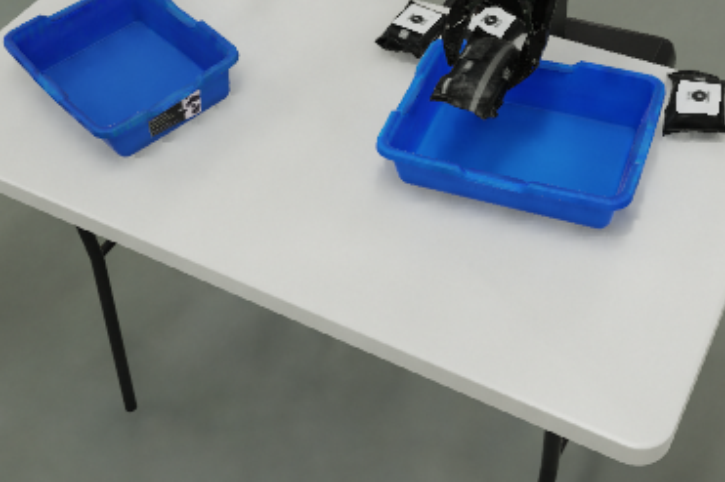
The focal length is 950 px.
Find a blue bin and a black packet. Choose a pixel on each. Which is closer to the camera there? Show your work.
Blue bin: pixel (102, 63), depth: about 148.7 cm
Black packet: pixel (473, 79), depth: about 114.0 cm
Comparison: 114.0 < 148.7
Answer: black packet
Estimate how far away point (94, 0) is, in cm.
149.5
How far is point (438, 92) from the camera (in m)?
1.146
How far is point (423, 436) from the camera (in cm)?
184.3
